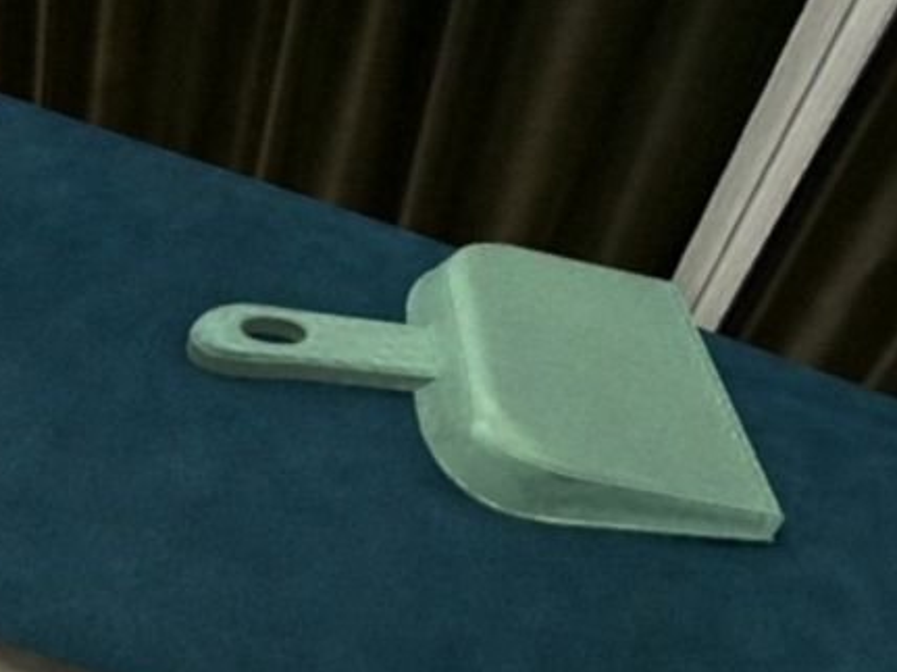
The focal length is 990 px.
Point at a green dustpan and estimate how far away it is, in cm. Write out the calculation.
Pixel: (531, 421)
Endpoints: (206, 312), (746, 434)
Apparent size = sqrt((746 - 206)^2 + (434 - 312)^2) = 554 px
Physical size: about 20.5 cm
Distance from the camera = focal length * physical size / apparent size = 990 * 20.5 / 554 = 36.6 cm
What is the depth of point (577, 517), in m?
0.328
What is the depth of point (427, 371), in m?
0.354
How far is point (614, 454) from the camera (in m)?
0.341
